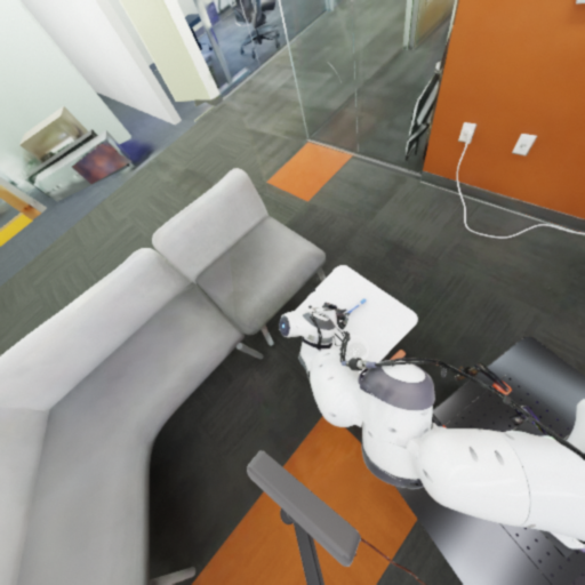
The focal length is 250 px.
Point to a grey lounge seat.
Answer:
(256, 286)

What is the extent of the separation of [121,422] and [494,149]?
266.0cm

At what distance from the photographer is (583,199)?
145.7cm

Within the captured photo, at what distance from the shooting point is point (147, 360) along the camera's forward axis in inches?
58.00

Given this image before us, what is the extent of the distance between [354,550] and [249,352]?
4.243 feet

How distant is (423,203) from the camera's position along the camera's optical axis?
6.509 ft

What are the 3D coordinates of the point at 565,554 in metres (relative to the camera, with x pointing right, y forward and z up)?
(0.580, 0.542, -0.558)

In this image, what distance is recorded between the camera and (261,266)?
1.546 metres

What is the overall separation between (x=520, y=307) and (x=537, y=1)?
1403 mm

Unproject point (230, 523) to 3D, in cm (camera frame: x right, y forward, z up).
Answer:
(-33.6, 137.7, -125.0)

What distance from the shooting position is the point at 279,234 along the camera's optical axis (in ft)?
5.349

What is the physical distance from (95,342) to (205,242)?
846 millimetres

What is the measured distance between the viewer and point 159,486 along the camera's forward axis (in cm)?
155.4

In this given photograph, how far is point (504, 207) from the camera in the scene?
1.796 metres

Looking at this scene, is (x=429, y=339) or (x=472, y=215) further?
(x=472, y=215)

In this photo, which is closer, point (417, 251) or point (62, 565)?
point (62, 565)

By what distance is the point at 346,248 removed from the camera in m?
1.981

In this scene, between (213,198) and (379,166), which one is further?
(379,166)
